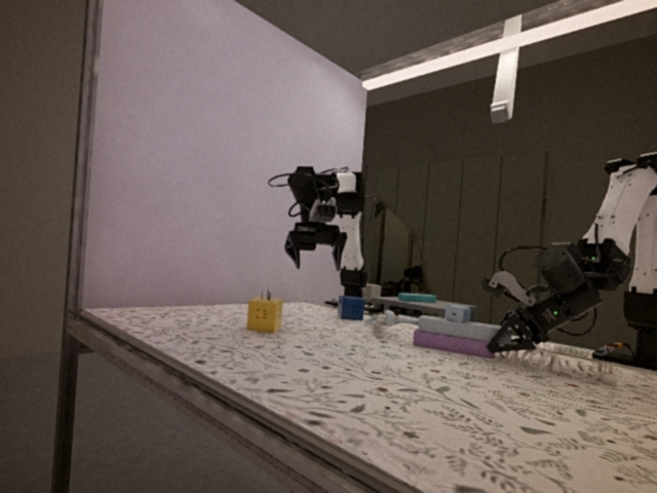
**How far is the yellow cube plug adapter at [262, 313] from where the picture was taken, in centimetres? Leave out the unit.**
78.4

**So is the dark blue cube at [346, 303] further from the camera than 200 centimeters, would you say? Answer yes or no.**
no

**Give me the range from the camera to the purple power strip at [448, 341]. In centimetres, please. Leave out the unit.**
75.4

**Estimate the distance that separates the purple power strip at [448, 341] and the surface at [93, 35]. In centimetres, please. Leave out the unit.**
105.8

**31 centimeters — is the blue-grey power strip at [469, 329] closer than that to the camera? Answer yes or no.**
no

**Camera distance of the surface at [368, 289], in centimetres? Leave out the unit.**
242.9

